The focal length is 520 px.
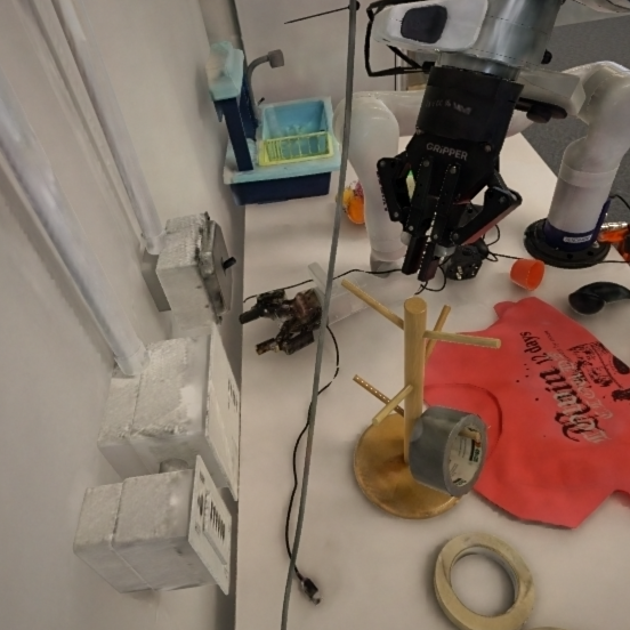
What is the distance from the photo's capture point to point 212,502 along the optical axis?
0.399 m

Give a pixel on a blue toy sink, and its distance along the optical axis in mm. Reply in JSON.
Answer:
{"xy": [229, 87], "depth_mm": 1098}

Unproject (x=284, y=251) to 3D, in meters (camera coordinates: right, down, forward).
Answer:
(-0.070, -0.144, 1.175)

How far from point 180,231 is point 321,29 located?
1.150 metres

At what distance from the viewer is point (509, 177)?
4.201 feet

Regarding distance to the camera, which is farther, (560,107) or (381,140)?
(381,140)

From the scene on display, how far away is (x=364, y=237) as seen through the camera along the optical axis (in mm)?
1177

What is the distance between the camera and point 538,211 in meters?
1.171

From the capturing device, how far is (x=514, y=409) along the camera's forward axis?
2.615 ft

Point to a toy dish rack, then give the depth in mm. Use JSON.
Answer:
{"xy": [263, 162], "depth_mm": 1257}

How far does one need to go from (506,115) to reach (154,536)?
0.405m

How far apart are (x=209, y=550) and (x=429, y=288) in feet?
2.476

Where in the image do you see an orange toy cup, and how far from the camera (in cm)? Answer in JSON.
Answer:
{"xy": [533, 271], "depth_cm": 101.4}

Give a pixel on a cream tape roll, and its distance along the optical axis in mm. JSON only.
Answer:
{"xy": [510, 556], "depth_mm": 649}

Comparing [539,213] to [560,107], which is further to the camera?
[539,213]

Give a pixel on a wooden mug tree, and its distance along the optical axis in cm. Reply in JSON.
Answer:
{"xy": [402, 490], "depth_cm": 73.2}

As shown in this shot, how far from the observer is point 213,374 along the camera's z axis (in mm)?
458

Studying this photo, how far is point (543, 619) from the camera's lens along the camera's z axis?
61.9cm

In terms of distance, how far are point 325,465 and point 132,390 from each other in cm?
41.0

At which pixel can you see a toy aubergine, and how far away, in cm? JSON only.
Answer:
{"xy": [581, 304], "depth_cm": 91.7}

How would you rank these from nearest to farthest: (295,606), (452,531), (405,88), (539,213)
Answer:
(295,606)
(452,531)
(539,213)
(405,88)

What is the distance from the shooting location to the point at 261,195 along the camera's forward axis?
4.310 feet

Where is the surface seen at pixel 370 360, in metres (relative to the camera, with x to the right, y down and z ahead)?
(0.098, 0.080, 0.924)
